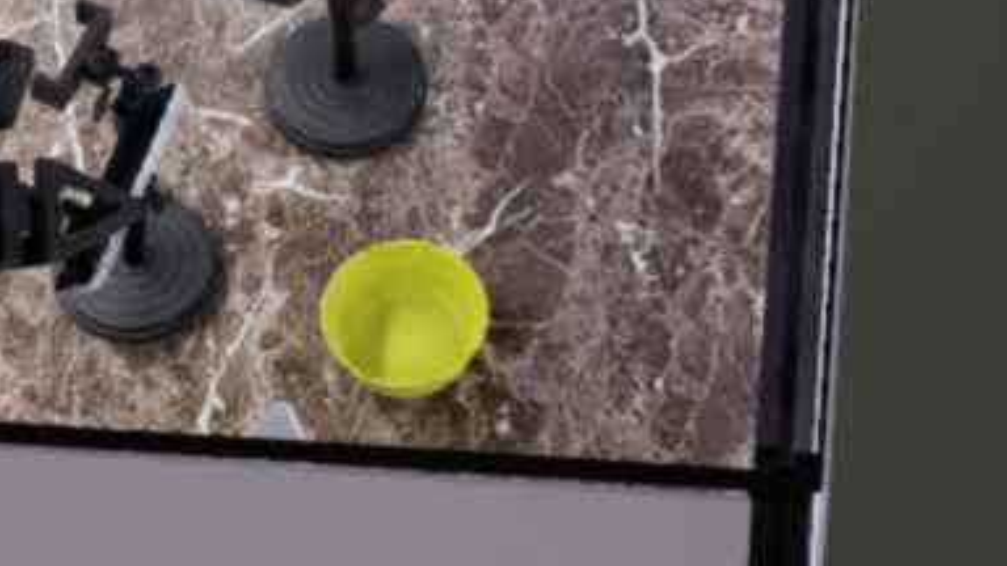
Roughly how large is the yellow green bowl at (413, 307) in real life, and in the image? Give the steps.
Real size ≈ 10.8 cm
Edge pixels: (349, 370), (461, 258)
Apparent size = √((461 − 349)² + (370 − 258)²) = 158 px
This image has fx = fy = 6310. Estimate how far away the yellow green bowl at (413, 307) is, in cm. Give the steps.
Distance from the camera = focal length × real size / apparent size = 6310 × 10.8 / 158 = 431.3 cm
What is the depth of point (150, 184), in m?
4.213
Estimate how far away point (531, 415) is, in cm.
427.7
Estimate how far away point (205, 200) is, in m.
4.376
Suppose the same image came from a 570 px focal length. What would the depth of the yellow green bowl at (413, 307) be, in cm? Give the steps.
Distance from the camera = focal length × real size / apparent size = 570 × 10.8 / 158 = 39.0 cm
